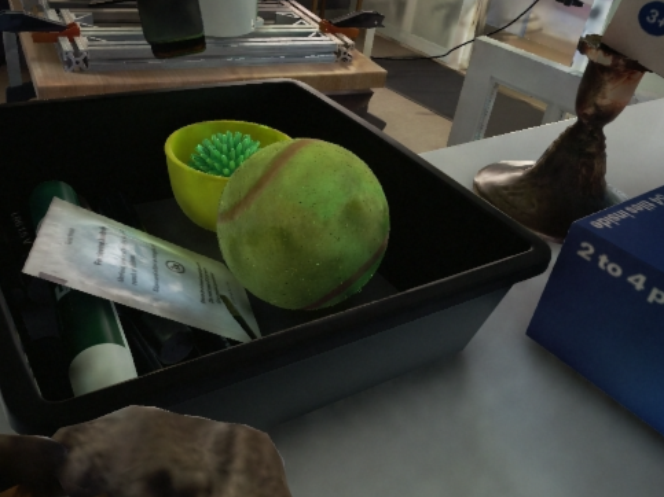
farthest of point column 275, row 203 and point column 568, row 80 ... Point column 568, row 80.
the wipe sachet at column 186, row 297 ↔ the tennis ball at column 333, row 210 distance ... 58 mm.
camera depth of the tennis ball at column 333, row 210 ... 207 mm.
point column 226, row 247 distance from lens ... 220 mm.
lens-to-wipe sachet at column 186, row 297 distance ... 212 mm.
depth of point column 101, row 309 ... 187 mm.
